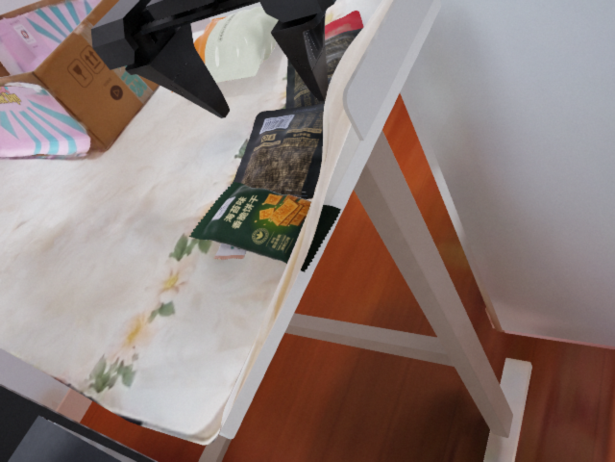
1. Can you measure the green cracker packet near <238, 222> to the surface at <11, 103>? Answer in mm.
about 364 mm
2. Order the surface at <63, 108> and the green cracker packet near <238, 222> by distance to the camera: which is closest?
the green cracker packet near <238, 222>
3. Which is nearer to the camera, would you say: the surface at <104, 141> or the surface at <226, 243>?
the surface at <226, 243>
